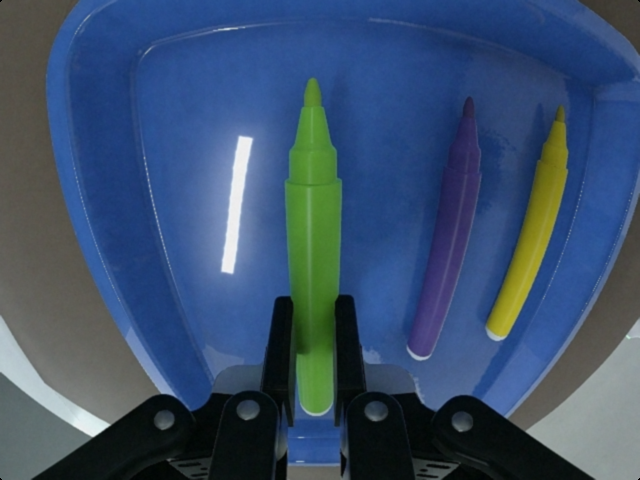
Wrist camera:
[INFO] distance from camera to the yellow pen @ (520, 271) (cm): 10.7
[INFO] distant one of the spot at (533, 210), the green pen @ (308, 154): spot at (533, 210)
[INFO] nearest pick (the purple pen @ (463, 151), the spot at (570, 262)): purple pen @ (463, 151)
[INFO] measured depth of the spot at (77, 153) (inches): 2.6
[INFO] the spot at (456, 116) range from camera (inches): 3.5
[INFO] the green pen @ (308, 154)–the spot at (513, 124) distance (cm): 9.1
